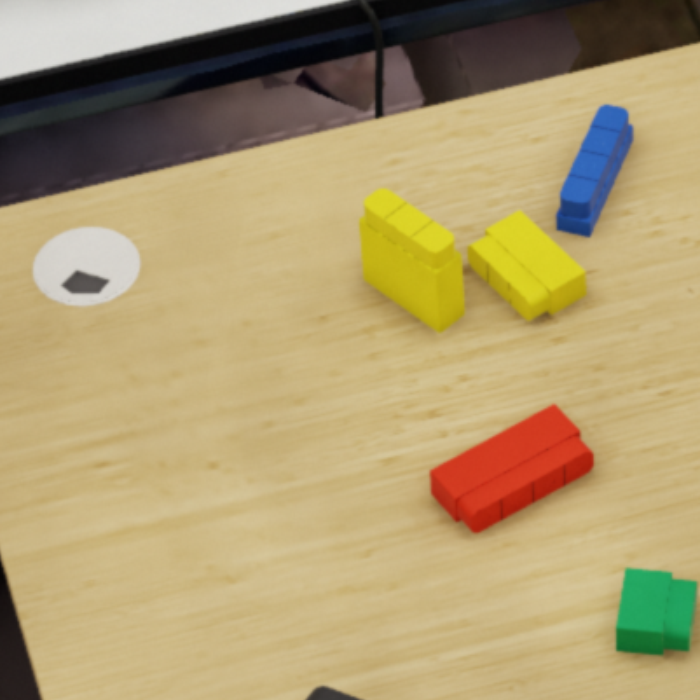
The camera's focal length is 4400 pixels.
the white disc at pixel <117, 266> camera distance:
385 cm
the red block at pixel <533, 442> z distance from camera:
365 cm
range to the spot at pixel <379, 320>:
380 cm
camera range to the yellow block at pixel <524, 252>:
380 cm
